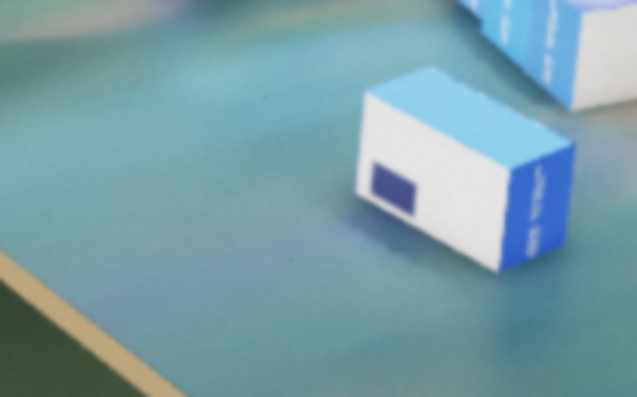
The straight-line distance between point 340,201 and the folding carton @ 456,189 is 0.13 metres.
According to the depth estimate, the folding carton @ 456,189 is 3.63 metres from the camera.
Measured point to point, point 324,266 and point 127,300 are 0.18 metres apart.
